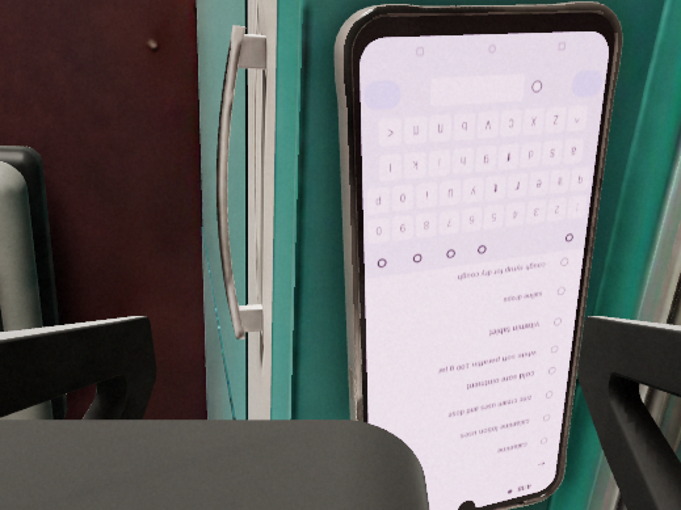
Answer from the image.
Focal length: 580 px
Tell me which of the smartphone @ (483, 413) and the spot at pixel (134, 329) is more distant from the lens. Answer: The smartphone @ (483, 413)
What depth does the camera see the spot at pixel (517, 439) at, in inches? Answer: Approximately 7.6 inches
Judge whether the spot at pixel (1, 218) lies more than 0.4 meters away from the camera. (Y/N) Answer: Y
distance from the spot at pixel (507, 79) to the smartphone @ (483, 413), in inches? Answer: Approximately 4.1 inches
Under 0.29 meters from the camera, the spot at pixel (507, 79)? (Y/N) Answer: Y
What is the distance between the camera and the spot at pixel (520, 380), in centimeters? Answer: Approximately 18.4 centimeters
